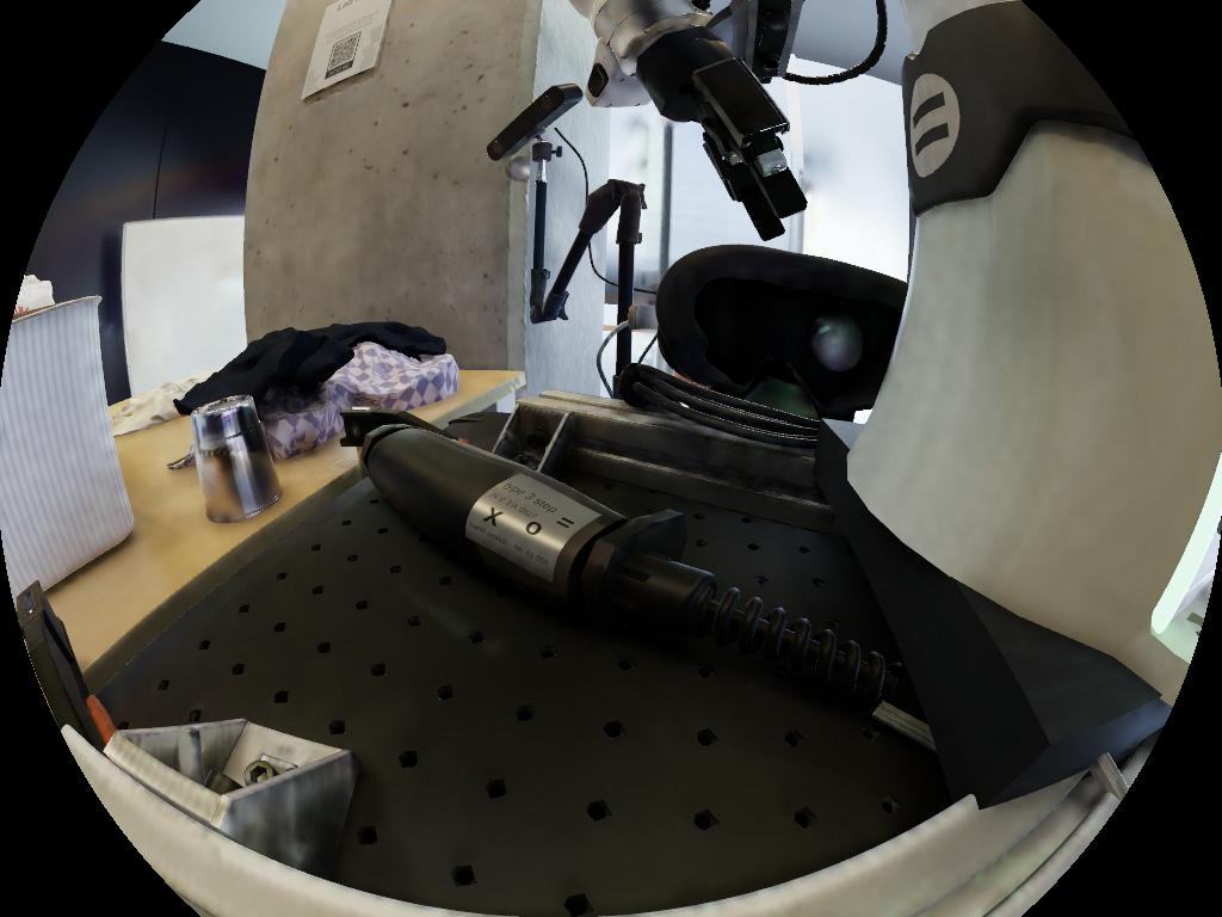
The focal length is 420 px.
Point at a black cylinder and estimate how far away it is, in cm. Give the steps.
Pixel: (588, 555)
Opposite edges: (613, 623), (649, 514)
Size in pixels = sqrt((649 - 613)^2 + (623 - 514)^2) = 115 px
Actual size ≈ 3.8 cm
Distance from the camera = focal length * actual size / size in pixels = 420 * 3.8 / 115 = 13.9 cm
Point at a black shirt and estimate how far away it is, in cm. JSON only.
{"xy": [302, 357], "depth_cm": 29.4}
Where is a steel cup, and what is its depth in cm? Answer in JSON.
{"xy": [220, 456], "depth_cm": 18.2}
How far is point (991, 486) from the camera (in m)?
0.063
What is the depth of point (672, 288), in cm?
20.8
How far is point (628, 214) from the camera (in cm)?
34.1
